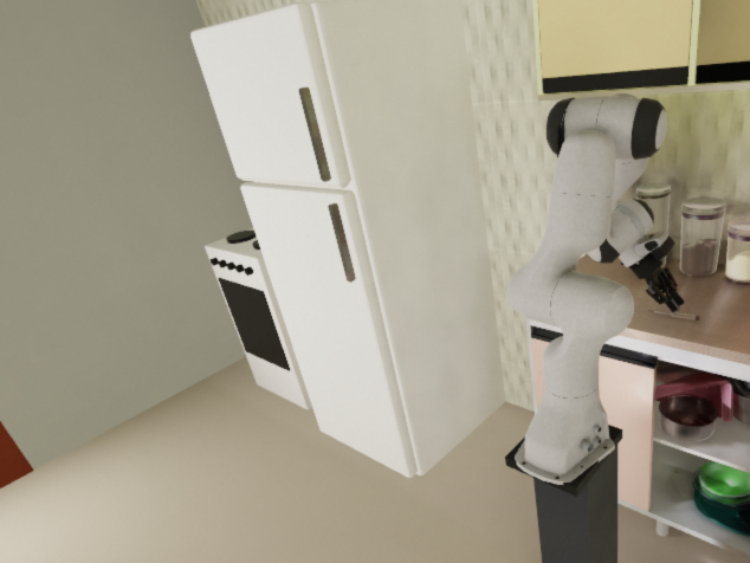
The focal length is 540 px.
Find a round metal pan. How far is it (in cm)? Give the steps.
Location: (681, 426)
Opposite edges: (660, 417), (718, 417)
Apparent size = 718 − 660 = 58 px
Actual size ≈ 16.8 cm
Depth = focal length × actual size / apparent size = 540 × 16.8 / 58 = 156.4 cm
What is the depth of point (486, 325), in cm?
238.7
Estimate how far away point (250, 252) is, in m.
2.556
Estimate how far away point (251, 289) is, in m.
2.631
